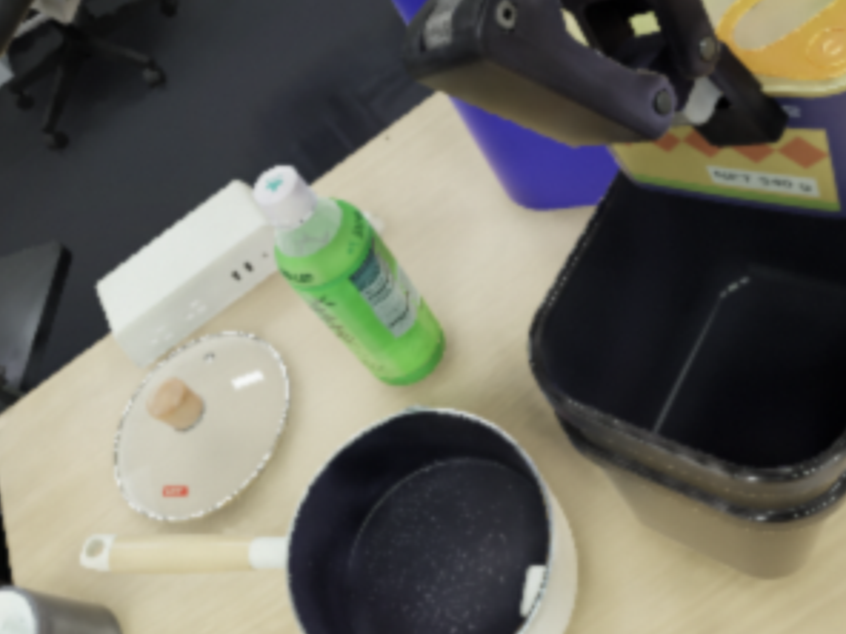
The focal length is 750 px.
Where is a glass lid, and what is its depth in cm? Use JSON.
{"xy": [184, 464], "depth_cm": 59.5}
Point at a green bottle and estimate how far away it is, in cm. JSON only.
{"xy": [412, 338], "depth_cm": 53.7}
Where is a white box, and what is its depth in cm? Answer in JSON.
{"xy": [167, 298], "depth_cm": 65.8}
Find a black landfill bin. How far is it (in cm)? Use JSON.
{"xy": [735, 541], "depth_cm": 35.0}
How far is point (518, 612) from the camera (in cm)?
46.1
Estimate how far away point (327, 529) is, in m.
0.496
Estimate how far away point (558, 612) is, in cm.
41.9
